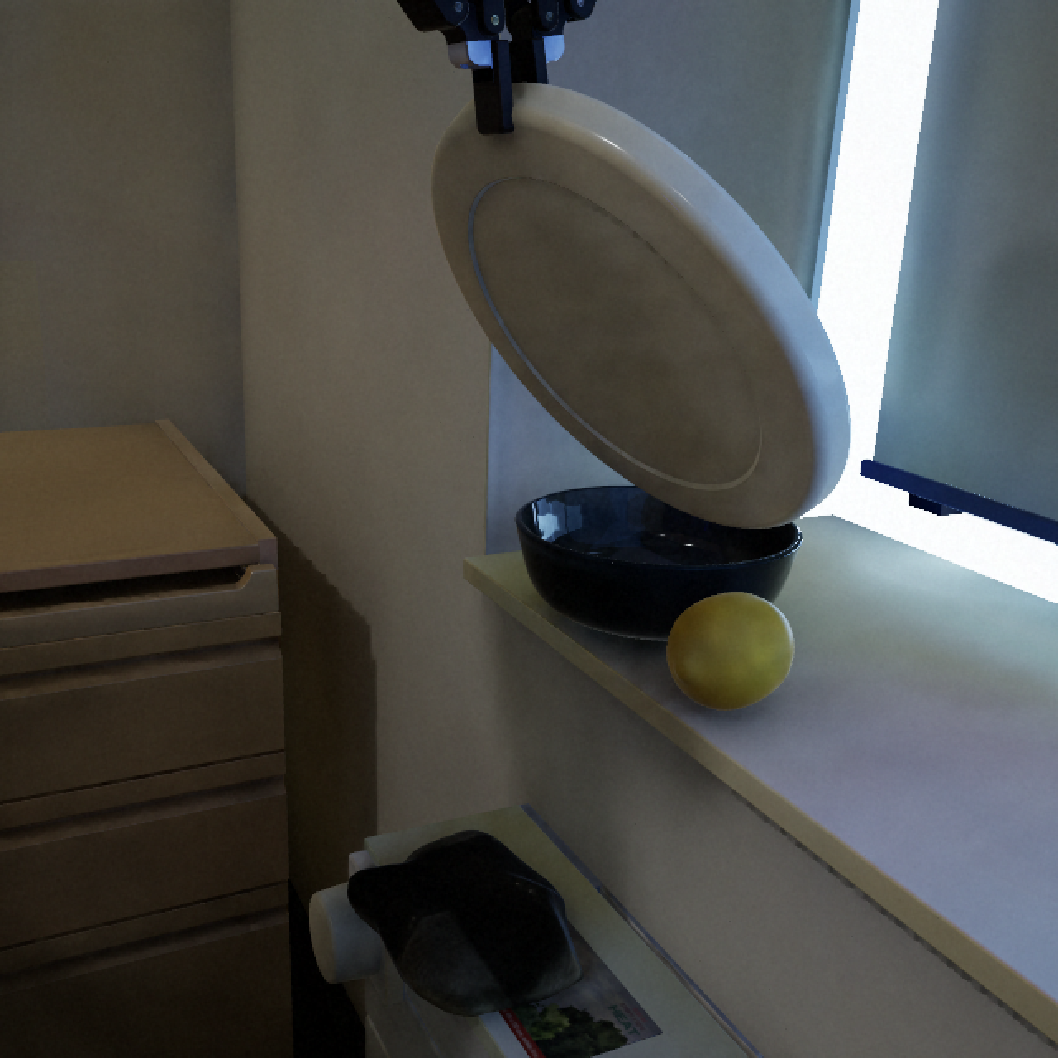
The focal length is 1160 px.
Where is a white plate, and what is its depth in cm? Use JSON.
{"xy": [675, 293], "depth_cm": 50.9}
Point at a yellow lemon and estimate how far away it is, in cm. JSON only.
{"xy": [708, 662], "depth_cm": 62.1}
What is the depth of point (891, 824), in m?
0.543
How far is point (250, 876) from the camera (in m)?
1.121
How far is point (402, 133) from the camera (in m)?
0.975
